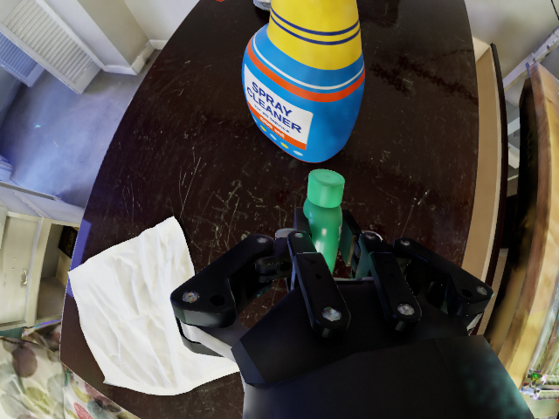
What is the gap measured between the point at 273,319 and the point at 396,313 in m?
0.04

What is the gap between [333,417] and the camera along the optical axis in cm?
3.2

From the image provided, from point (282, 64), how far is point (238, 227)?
0.566 ft

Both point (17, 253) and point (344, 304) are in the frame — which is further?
point (17, 253)

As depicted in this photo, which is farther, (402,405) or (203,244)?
(203,244)

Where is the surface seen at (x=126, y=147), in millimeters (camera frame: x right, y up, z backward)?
(-203, 81, -294)

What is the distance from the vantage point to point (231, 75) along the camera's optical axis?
11.85 inches

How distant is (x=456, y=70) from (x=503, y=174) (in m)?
0.18

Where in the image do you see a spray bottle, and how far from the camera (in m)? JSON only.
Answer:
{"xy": [305, 91], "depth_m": 0.155}

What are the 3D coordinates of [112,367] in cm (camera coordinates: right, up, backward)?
(-22.1, -20.8, -24.7)

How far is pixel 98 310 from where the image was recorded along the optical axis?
0.26m

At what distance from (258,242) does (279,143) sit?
162 mm

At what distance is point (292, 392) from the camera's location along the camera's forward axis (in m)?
0.04

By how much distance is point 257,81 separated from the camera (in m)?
0.18

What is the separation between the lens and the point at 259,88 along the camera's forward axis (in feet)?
0.61

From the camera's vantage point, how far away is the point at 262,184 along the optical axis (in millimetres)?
277

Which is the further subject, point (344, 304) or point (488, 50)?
point (488, 50)

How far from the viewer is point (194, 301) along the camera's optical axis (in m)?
0.08
